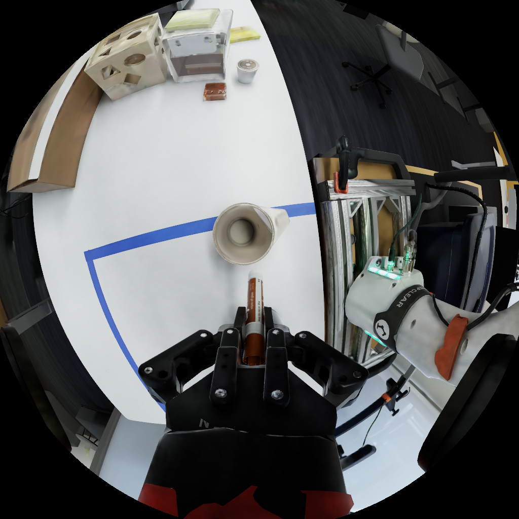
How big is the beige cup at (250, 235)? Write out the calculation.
Real size ~ 8.7 cm
Opposite edges: (212, 228), (277, 240)
Size in the image = sqrt((277 - 212)**2 + (240 - 228)**2) = 66 px
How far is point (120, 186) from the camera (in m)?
0.285
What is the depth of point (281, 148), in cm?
31.8
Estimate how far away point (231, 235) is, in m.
0.334
